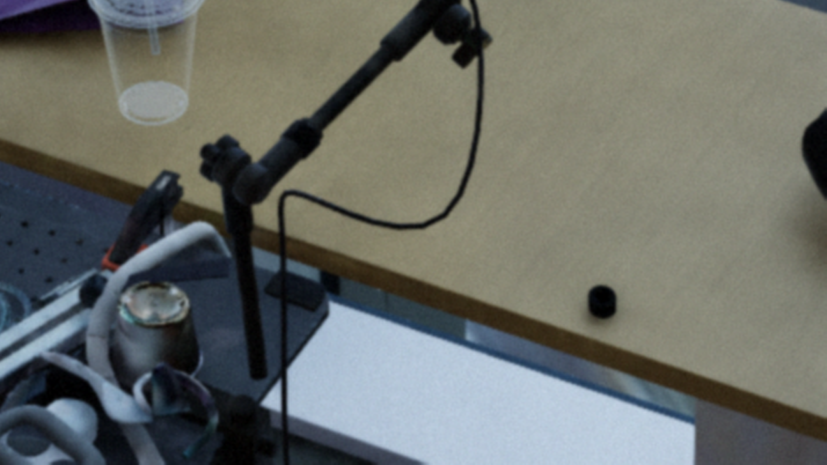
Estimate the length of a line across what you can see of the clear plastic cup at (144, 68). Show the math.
Physical size ~ 6.7 cm
Edge pixels: (111, 71), (191, 66)
Size in the image = sqrt((191 - 111)**2 + (71 - 66)**2) = 80 px
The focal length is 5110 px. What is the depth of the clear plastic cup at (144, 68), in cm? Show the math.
Depth = focal length * physical size / size in the image = 5110 * 6.7 / 80 = 428.0 cm
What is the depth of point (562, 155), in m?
4.191
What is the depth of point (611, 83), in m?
4.263
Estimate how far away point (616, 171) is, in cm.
417.1
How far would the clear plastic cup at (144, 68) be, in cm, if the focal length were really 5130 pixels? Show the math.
Depth = focal length * physical size / size in the image = 5130 * 6.7 / 80 = 429.6 cm
